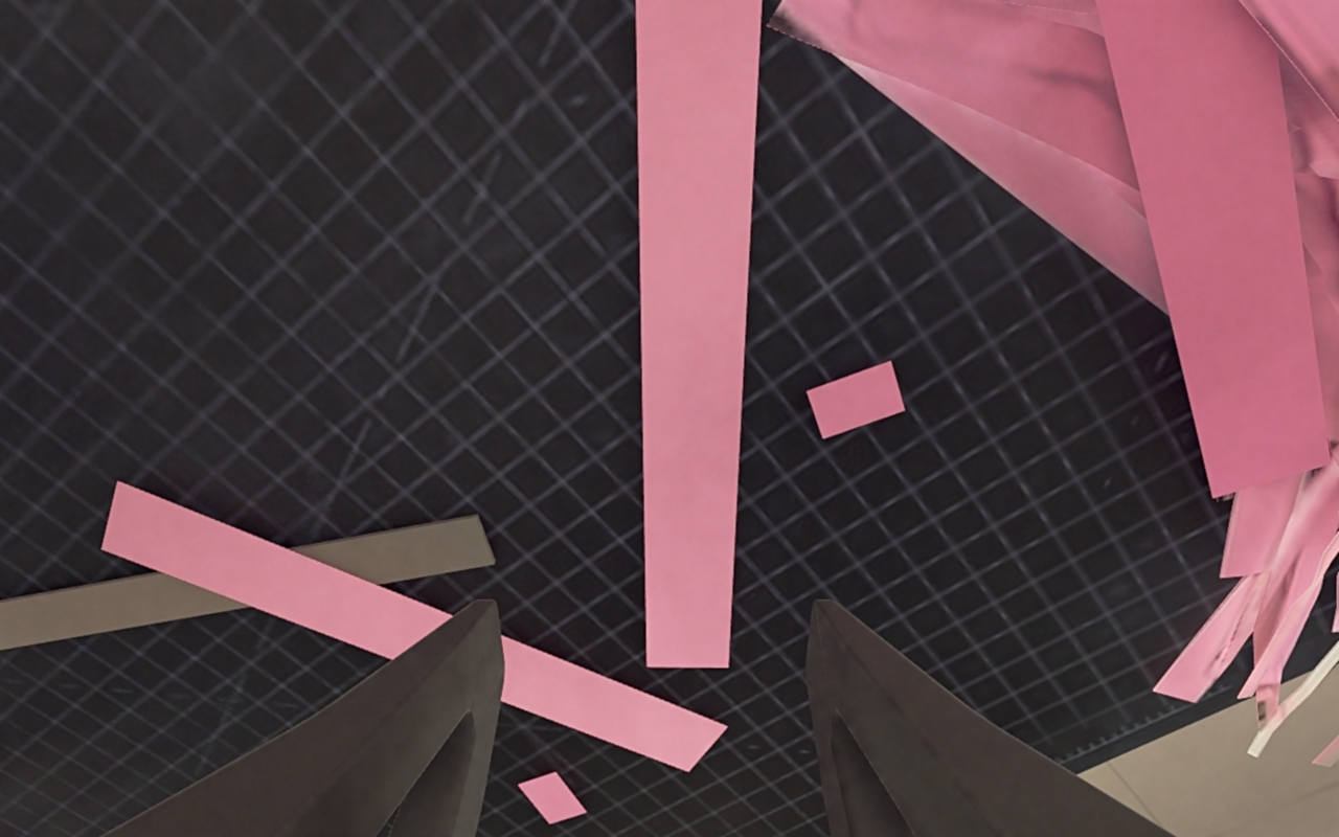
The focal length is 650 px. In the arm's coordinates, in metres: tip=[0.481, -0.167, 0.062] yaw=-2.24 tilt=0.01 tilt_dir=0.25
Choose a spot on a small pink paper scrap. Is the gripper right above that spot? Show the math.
Small pink paper scrap: pixel (551, 786)
Going straight down, the gripper lands at: (661, 469)
Error right in the picture ≈ -0.032 m
Error up in the picture ≈ -0.100 m
Picture right, in the arm's axes = (cos(yaw), sin(yaw)) = (cos(-2.24), sin(-2.24)) = (-0.620, -0.784)
Picture up, in the arm's axes = (-sin(yaw), cos(yaw)) = (0.784, -0.620)
Move = error right × picture right + error up × picture up = -0.032 × (-0.620, -0.784) + (-0.100) × (0.784, -0.620) = (-0.059, 0.087) m
Goal = tip + move = (0.481, -0.167) + (-0.059, 0.087) = (0.422, -0.080) m
Length of the move = √((-0.059)² + 0.087²) = 0.105 m
Lined up (within 0.02 m)? 0.105 ≥ 0.02, so no
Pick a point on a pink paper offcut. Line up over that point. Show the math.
Pink paper offcut: pixel (1252, 683)
Going straight down, the gripper lands at: (661, 469)
Error right in the picture ≈ 0.141 m
Error up in the picture ≈ -0.054 m
Picture right, in the arm's axes = (cos(yaw), sin(yaw)) = (cos(-2.24), sin(-2.24)) = (-0.620, -0.784)
Picture up, in the arm's axes = (-sin(yaw), cos(yaw)) = (0.784, -0.620)
Move = error right × picture right + error up × picture up = 0.141 × (-0.620, -0.784) + (-0.054) × (0.784, -0.620) = (-0.130, -0.077) m
Goal = tip + move = (0.481, -0.167) + (-0.130, -0.077) = (0.351, -0.244) m
Length of the move = √((-0.130)² + (-0.077)²) = 0.151 m
Lined up before the move (within 0.02 m)? 0.151 ≥ 0.02, so no
